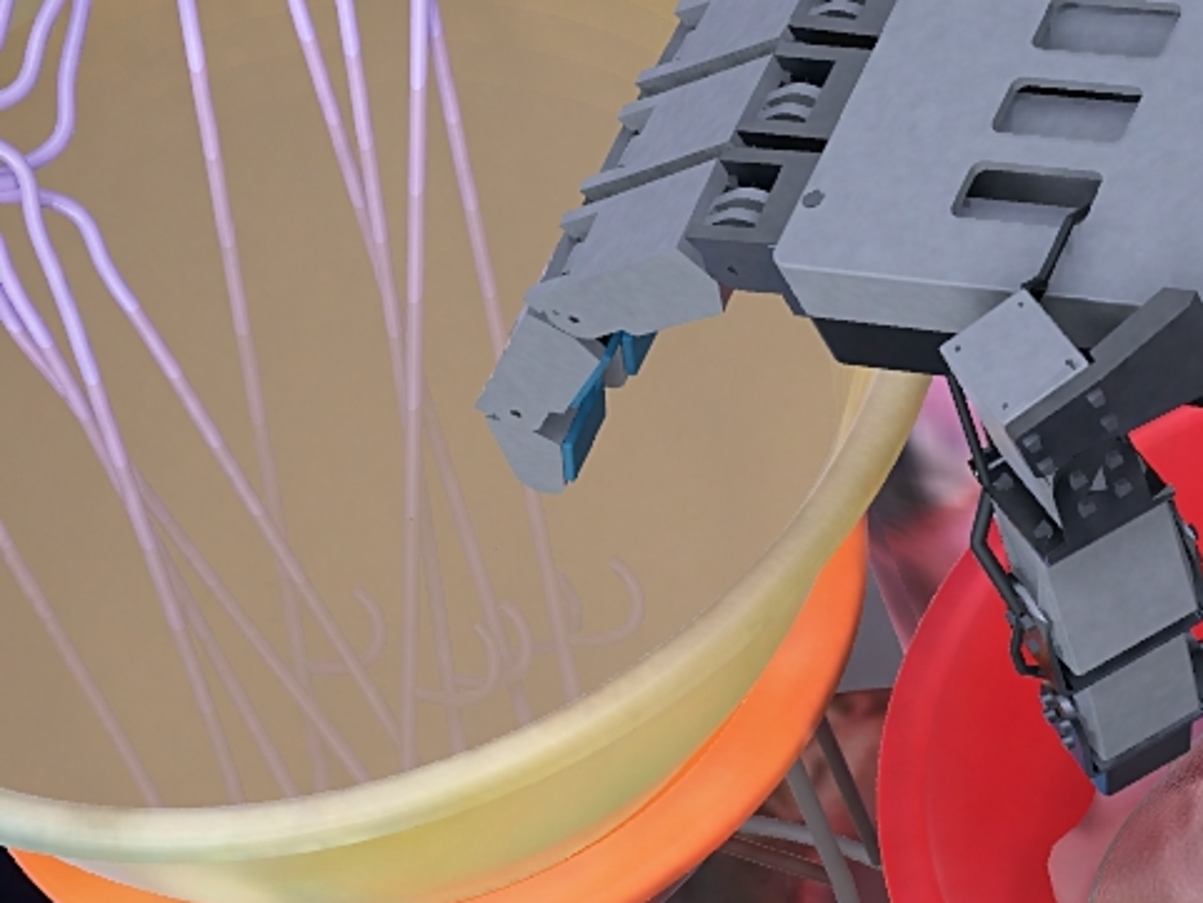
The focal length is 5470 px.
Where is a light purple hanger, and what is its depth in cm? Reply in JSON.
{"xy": [31, 216], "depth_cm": 159.1}
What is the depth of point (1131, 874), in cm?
185.3
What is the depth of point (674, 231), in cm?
125.5
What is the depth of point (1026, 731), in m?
1.868
